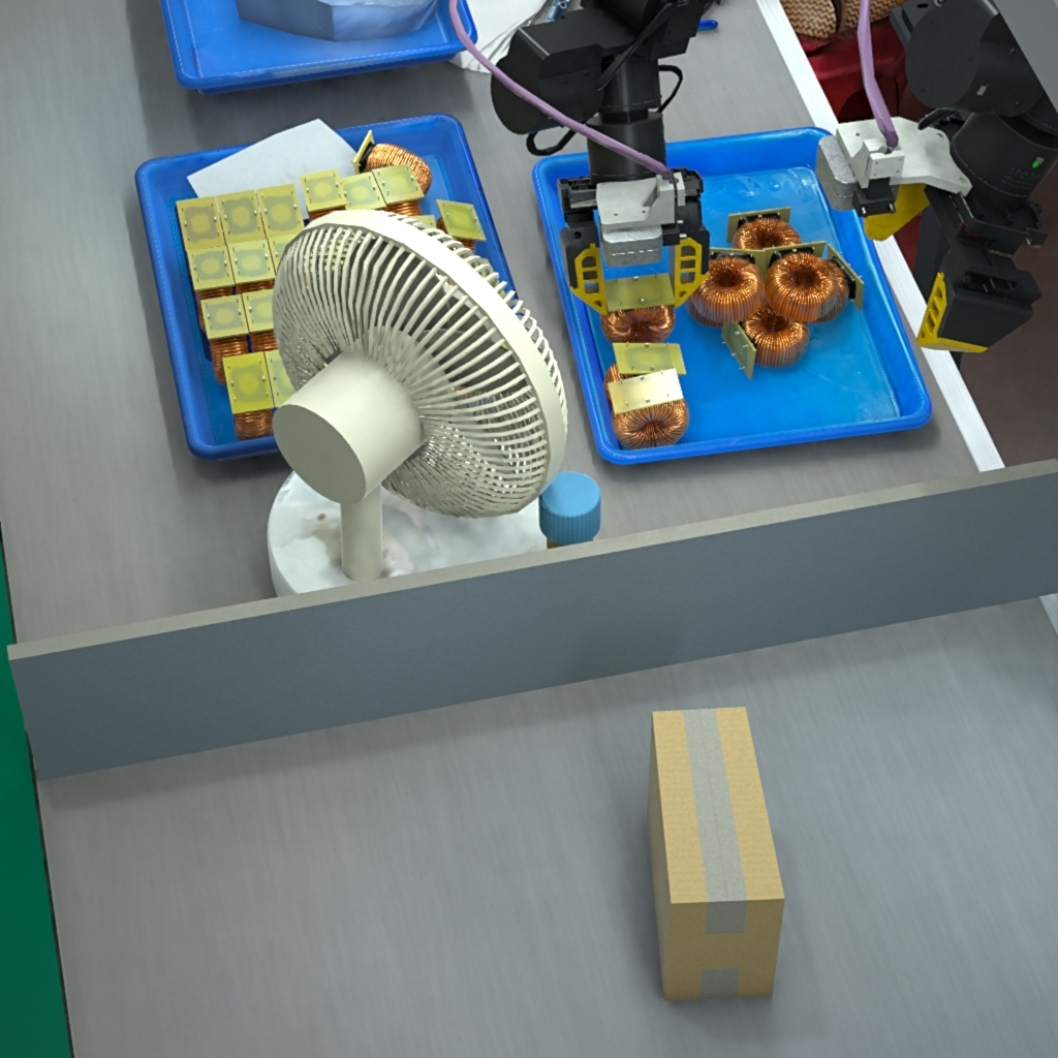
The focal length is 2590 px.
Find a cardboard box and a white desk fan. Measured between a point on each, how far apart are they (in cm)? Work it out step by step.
Cardboard box: at (702, 780), depth ≈ 157.4 cm
White desk fan: at (377, 313), depth ≈ 170.1 cm
Difference in the image plane ≈ 35.9 cm
Depth difference = 170.1 − 157.4 = 12.7 cm
Total distance = √(difference in the image plane² + depth difference²) = √(35.9² + 12.7²) = 38.1 cm
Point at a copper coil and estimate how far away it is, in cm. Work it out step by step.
Pixel: (642, 413)
Edge pixels: (611, 420), (685, 403)
Size in the image = √((685 − 611)² + (420 − 403)²) = 76 px
Actual size ≈ 5.5 cm
Distance = focal length × actual size ÷ size in the image = 2590 × 5.5 ÷ 76 = 187.4 cm
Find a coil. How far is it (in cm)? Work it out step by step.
Pixel: (782, 285)
Edge pixels: (795, 244), (806, 321)
Size in the image = √((806 − 795)² + (321 − 244)²) = 78 px
Actual size ≈ 6.1 cm
Distance = focal length × actual size ÷ size in the image = 2590 × 6.1 ÷ 78 = 202.6 cm
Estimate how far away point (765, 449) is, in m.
1.904
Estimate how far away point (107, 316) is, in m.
1.998
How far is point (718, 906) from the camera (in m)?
1.522
